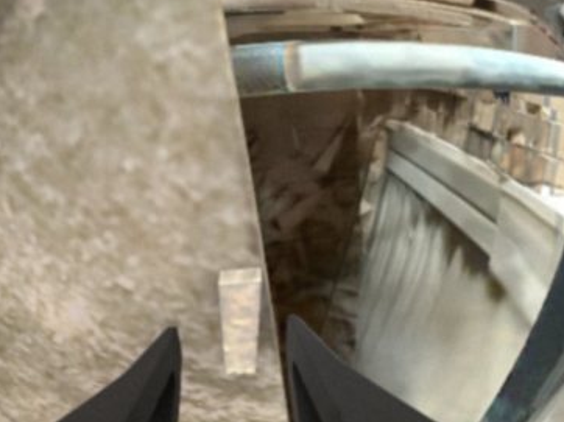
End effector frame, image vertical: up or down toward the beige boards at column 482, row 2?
up
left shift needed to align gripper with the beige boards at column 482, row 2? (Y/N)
N
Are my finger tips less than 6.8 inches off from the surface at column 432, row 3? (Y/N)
N
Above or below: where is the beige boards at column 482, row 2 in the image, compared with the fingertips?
above
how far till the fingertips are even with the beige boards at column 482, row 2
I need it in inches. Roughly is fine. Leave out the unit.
9
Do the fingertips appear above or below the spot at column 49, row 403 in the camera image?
above
